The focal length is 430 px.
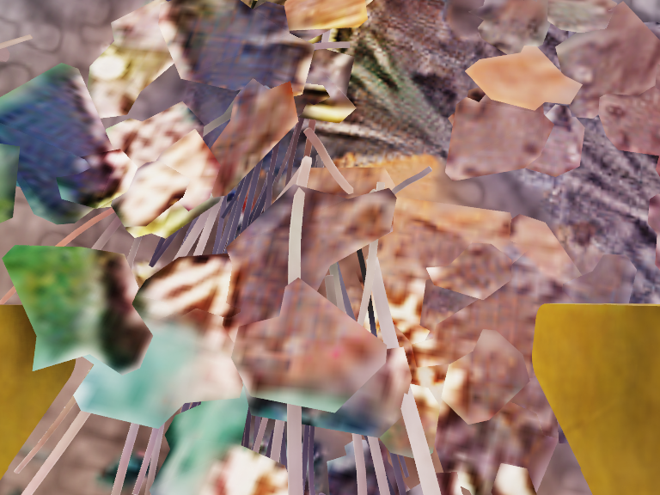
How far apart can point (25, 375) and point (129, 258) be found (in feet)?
0.143

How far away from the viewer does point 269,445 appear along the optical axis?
109mm

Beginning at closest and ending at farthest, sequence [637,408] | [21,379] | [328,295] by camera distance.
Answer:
[637,408]
[21,379]
[328,295]

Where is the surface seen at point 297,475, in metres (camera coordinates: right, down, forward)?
(-0.005, 0.039, 0.073)

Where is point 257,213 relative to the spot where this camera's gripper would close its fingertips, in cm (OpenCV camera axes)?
(-1.4, -2.7, 3.3)

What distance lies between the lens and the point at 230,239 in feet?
0.390

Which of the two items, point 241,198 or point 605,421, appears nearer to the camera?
point 605,421

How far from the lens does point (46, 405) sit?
0.273ft

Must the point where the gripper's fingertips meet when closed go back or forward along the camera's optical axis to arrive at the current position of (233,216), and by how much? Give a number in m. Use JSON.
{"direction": "forward", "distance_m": 0.034}

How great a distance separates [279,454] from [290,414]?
3.6 centimetres

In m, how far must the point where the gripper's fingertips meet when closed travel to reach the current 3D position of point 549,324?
0.048

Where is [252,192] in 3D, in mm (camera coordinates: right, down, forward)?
(-22, -16, 121)

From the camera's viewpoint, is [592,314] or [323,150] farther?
[323,150]

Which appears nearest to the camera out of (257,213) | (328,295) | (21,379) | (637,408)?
(637,408)

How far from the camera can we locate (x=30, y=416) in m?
0.079

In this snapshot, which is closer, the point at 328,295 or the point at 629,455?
the point at 629,455

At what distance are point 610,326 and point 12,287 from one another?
13.7cm

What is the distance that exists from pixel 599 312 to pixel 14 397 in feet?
0.321

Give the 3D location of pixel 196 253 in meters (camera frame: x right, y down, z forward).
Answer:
(-0.036, 0.002, 0.116)

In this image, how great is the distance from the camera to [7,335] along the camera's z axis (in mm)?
74

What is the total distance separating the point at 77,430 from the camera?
10.9 cm

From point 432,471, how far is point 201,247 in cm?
7.7

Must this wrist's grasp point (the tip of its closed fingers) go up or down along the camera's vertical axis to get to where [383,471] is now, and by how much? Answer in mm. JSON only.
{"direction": "down", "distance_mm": 35}

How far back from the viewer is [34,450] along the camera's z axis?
10.8 cm

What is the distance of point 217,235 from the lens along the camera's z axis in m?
0.120

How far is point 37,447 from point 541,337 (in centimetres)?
12.1

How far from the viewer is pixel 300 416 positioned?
0.248 feet
